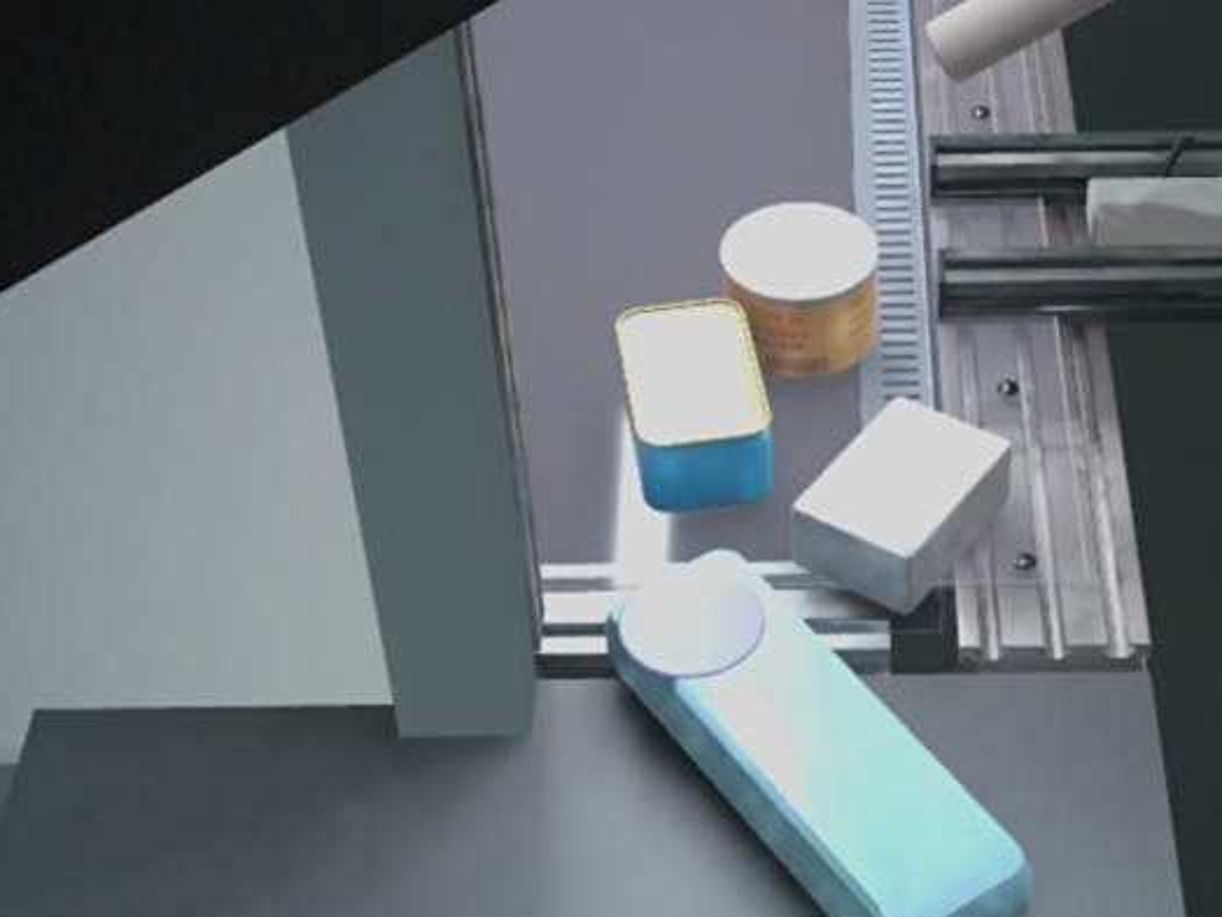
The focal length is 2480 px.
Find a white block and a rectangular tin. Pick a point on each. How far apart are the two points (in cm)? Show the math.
White block: pixel (882, 505), depth: about 116.1 cm
Rectangular tin: pixel (679, 362), depth: about 123.3 cm
Difference in the image plane: about 12.1 cm
Depth difference = 123.3 - 116.1 = 7.2 cm
Total distance = sqrt(difference in the image plane^2 + depth difference^2) = sqrt(12.1^2 + 7.2^2) = 14.1 cm
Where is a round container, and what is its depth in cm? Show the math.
Location: (810, 269)
Opposite edges: (799, 203), (799, 377)
Span in the image = 377 - 203 = 174 px
True span: about 9.5 cm
Distance = focal length * true span / span in the image = 2480 * 9.5 / 174 = 135.4 cm
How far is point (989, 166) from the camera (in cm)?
139.0
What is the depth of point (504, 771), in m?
1.110
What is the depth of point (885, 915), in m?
0.995
